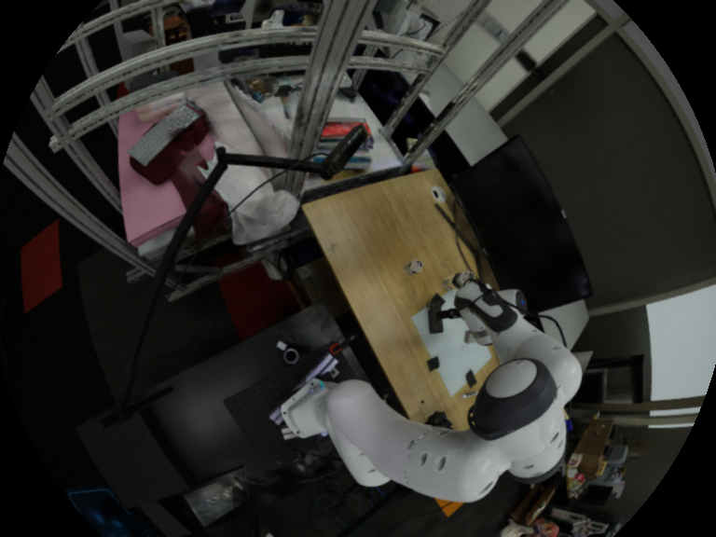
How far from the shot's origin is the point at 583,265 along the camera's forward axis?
2.417ft

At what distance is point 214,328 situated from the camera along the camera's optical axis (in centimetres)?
134.6

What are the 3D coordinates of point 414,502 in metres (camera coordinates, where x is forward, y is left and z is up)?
(1.409, -0.455, -1.893)

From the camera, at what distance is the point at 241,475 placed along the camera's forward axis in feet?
2.00

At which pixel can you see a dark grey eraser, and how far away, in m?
(433, 322), 0.950 m

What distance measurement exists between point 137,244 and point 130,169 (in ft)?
1.00

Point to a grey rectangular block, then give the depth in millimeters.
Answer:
(151, 149), 600 millimeters

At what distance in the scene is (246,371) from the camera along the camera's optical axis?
2.471 feet

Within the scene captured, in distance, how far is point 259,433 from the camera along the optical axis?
2.271ft

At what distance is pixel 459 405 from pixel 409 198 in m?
0.94

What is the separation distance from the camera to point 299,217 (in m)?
1.25

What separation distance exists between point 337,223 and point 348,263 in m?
0.16

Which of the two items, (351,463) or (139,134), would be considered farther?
(139,134)

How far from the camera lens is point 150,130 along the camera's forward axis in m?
0.60

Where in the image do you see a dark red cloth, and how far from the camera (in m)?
(175, 155), 0.668 m

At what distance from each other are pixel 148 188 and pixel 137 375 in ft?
4.03

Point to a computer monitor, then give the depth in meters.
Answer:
(522, 213), 0.895 meters

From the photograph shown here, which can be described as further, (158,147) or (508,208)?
(508,208)

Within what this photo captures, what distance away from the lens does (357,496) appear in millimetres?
1313

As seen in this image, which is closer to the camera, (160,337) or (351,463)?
(351,463)

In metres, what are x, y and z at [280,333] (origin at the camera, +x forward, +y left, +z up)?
(0.829, 0.267, -0.222)
